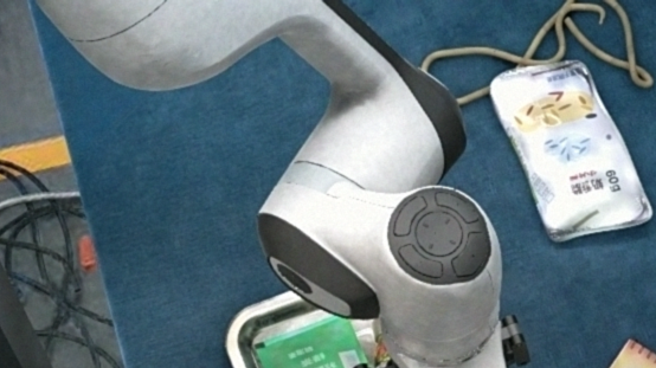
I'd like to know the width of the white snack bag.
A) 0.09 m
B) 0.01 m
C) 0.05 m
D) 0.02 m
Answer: A) 0.09 m
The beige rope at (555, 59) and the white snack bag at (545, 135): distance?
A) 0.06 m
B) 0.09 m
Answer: B) 0.09 m
